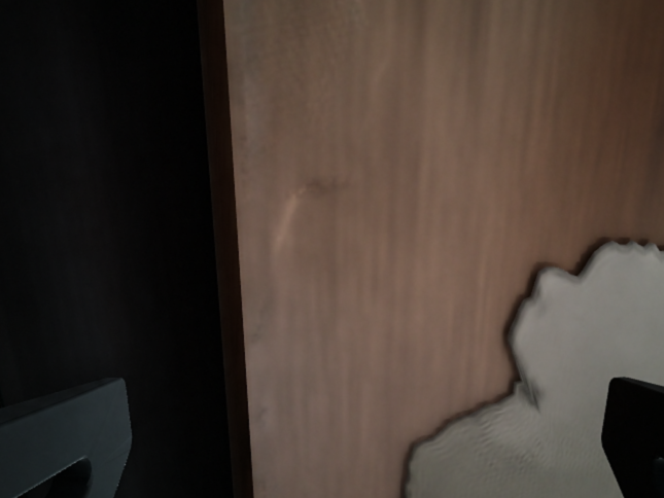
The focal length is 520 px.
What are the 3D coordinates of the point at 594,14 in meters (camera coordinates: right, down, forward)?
(0.054, -0.048, 0.105)

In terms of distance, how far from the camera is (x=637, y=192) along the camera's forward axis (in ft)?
0.406

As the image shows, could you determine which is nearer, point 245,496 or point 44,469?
point 44,469

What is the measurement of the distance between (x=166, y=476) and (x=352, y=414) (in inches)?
1.93

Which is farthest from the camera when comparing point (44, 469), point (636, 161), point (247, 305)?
point (636, 161)

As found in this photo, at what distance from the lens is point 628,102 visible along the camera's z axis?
115mm

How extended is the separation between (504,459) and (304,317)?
0.225ft

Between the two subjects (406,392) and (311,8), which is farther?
(406,392)

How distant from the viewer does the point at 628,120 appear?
0.116 m

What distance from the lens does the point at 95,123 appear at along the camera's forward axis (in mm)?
99

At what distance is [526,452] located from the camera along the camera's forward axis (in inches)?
5.24

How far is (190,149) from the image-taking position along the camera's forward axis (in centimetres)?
10.6

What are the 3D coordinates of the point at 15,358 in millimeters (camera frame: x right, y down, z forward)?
(-63, 22, 107)

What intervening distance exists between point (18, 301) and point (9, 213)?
18mm

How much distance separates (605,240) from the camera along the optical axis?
125 mm

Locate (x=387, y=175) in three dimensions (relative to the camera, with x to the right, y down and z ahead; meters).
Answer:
(0.011, -0.014, 0.100)

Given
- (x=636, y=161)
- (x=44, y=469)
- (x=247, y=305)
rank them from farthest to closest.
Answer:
(x=636, y=161), (x=247, y=305), (x=44, y=469)

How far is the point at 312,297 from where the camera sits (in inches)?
4.01

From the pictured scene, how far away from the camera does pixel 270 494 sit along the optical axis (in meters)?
0.112

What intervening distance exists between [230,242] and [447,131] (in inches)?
1.85

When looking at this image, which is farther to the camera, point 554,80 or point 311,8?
point 554,80

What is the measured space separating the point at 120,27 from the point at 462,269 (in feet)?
0.271

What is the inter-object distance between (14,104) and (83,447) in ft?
0.198
